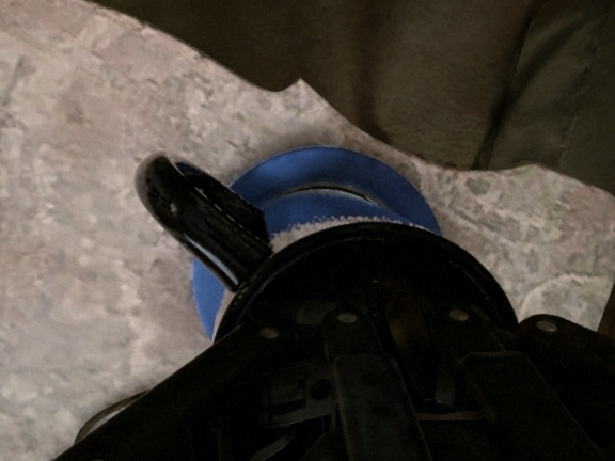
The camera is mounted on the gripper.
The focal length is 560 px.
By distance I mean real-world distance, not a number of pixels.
If I drew a straight line from point (x=292, y=446) to point (x=483, y=330), how long would it be? Tell me briefly.
=> Going straight from point (x=292, y=446) to point (x=483, y=330) covers 8 centimeters.
How far would I have to move to get from point (x=271, y=459) to point (x=109, y=350) in a straight line? Tell me briefly.
=> As the crow flies, point (x=271, y=459) to point (x=109, y=350) is 13 centimeters.
Point (x=292, y=446) is how far from the camera? Tell me briefly.
=> Point (x=292, y=446) appears at a camera distance of 17 centimeters.
Tell me the distance between the camera and point (x=483, y=330). Tell me briefly.
=> Point (x=483, y=330) appears at a camera distance of 12 centimeters.
If I'm looking through this camera, how far away is point (x=28, y=75)? Tell me briefly.
=> Point (x=28, y=75) is at a depth of 23 centimeters.
